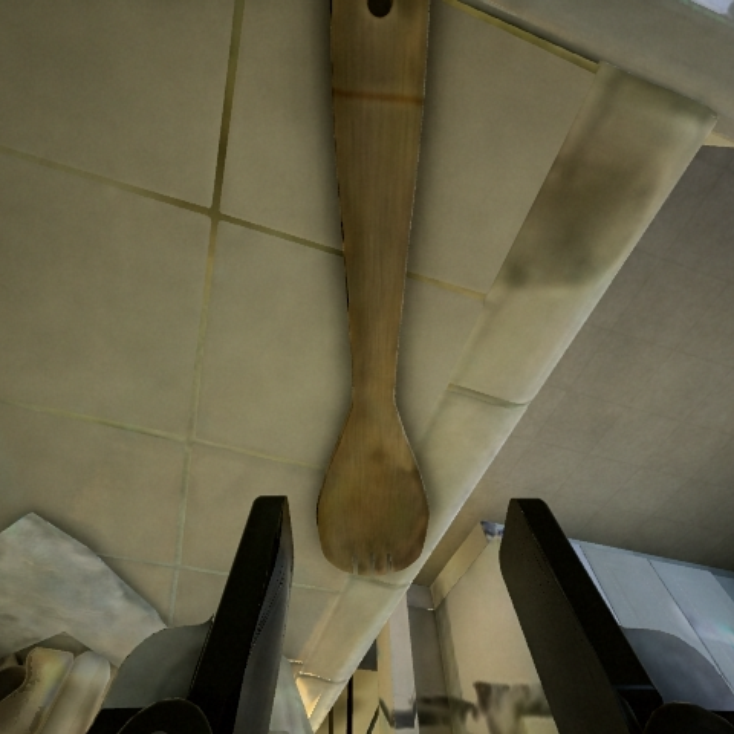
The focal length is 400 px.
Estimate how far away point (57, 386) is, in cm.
18.1
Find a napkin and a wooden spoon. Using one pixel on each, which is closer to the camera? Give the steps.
Napkin: at (26, 561), depth ≈ 23.3 cm
Wooden spoon: at (375, 106), depth ≈ 12.0 cm
Comparison: 12.0 < 23.3
Closer to the camera: wooden spoon
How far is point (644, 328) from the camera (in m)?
1.194
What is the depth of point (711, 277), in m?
1.113
